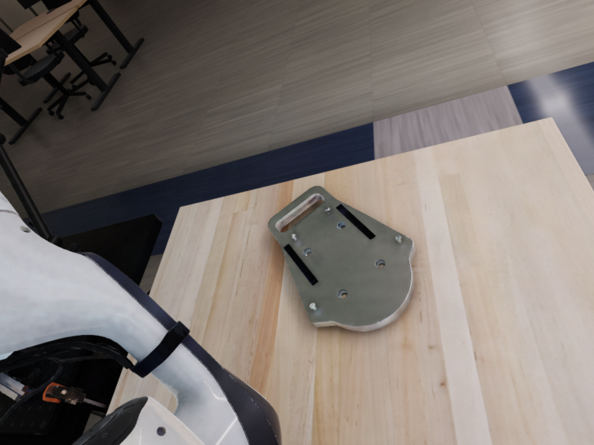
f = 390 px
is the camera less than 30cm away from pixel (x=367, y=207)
no
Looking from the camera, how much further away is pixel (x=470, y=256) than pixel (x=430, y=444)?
roughly 11.2cm
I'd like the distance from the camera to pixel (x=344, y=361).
roughly 52.1cm
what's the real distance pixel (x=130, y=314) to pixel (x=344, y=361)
roughly 30.6cm
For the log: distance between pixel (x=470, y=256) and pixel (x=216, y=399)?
roughly 38.8cm
